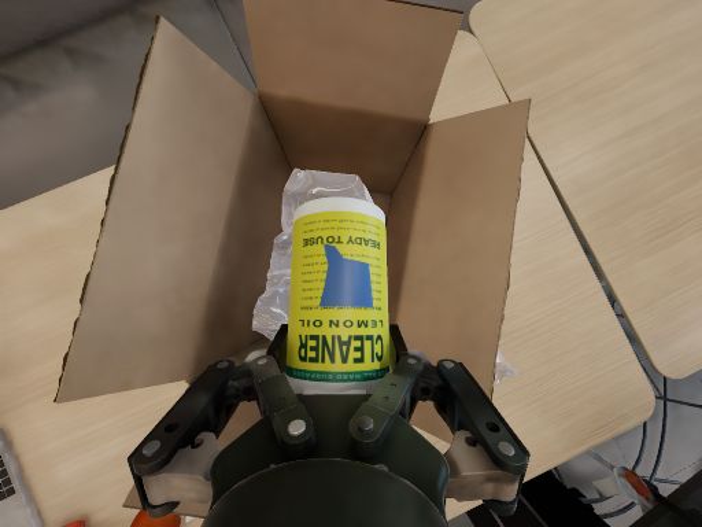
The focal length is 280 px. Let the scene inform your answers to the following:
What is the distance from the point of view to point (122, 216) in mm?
233

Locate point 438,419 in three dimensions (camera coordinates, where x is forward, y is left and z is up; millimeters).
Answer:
(262, -81, -145)

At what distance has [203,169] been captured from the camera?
285 millimetres

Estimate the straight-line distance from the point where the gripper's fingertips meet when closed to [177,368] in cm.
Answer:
19.7

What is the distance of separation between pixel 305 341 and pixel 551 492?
2.564 feet

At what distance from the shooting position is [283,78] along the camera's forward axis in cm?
30.7

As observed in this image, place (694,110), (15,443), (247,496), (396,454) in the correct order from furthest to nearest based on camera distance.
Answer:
(694,110)
(15,443)
(396,454)
(247,496)

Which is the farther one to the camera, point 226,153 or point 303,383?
point 226,153

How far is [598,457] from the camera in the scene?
54.9 cm

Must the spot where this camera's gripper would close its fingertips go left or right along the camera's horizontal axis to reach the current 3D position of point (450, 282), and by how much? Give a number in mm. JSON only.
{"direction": "right", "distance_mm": 106}

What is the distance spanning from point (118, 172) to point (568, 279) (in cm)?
73.8

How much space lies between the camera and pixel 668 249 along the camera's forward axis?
0.59 metres

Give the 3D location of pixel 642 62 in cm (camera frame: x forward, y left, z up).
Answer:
(62.7, -64.6, 44.6)

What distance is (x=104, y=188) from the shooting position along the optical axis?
57.7 centimetres

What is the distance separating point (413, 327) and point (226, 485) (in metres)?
0.23

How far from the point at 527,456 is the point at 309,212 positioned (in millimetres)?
154

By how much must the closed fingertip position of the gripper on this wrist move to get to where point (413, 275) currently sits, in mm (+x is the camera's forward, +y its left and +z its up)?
(98, -75, 36)

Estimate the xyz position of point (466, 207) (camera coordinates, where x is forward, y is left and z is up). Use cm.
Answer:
(28.1, -11.5, 5.5)

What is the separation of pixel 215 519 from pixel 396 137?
0.39 m

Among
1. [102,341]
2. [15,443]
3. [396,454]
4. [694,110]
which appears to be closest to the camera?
[396,454]

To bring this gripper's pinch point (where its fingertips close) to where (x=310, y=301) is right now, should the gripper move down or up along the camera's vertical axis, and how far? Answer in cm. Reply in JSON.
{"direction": "up", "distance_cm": 2.7}

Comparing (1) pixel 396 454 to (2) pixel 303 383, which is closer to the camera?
(1) pixel 396 454

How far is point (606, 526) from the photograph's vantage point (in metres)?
0.50

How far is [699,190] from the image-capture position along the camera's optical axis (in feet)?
1.99

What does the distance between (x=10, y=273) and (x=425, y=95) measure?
82.1 cm

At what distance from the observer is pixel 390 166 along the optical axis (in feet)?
1.49
